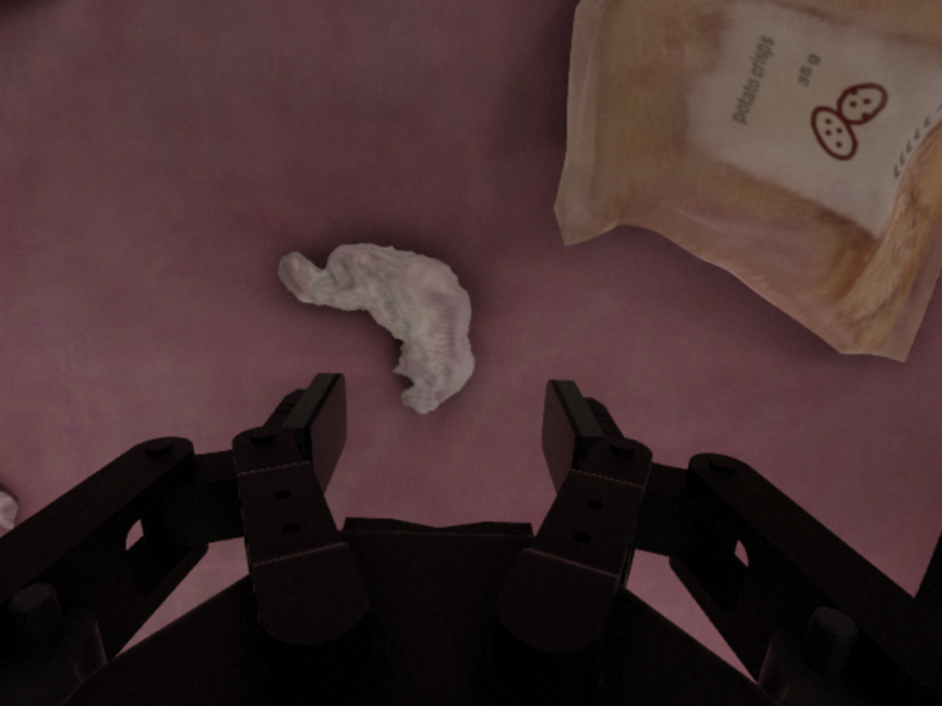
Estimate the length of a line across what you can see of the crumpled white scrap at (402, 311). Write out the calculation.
Actual span: about 6.1 cm
Edge pixels: (337, 247), (469, 377)
Apparent span = sqrt((469 - 337)^2 + (377 - 247)^2) = 185 px
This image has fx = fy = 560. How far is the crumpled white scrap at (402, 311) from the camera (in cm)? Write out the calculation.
Depth = focal length * actual span / apparent span = 560 * 6.1 / 185 = 18.5 cm
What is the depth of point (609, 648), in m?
0.069
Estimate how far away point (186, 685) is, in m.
0.062
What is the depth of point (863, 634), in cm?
7.1
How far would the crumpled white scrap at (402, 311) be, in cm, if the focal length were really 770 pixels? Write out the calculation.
Depth = focal length * actual span / apparent span = 770 * 6.1 / 185 = 25.4 cm
